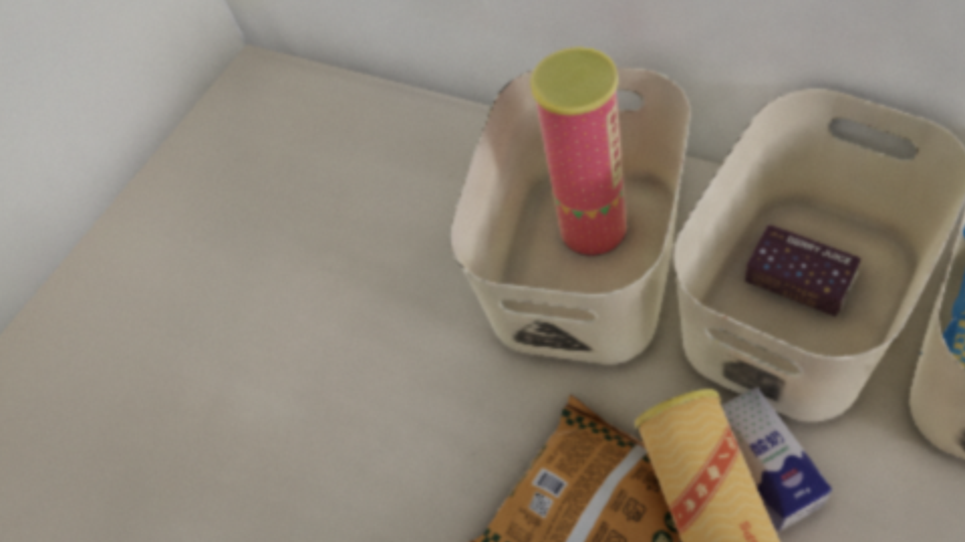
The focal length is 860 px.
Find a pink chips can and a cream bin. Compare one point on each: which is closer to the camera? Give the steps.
Pink chips can: at (575, 138), depth ≈ 70.2 cm
Cream bin: at (778, 162), depth ≈ 80.0 cm
Comparison: 70.2 < 80.0
Closer to the camera: pink chips can
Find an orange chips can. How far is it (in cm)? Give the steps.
Position in the image: (718, 486)
Edges: (681, 541), (765, 506)
Apparent size = √((765 − 681)² + (541 − 506)²) = 91 px
Actual size ≈ 6.6 cm
Distance from the camera = focal length × actual size / apparent size = 860 × 6.6 / 91 = 62.4 cm
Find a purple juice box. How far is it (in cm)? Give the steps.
Position in the image: (806, 260)
Edges: (753, 251), (849, 288)
Apparent size = √((849 − 753)² + (288 − 251)²) = 103 px
Actual size ≈ 8.8 cm
Distance from the camera = focal length × actual size / apparent size = 860 × 8.8 / 103 = 73.5 cm
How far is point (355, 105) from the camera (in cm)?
101.2
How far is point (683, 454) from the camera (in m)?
0.64
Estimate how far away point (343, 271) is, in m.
0.88
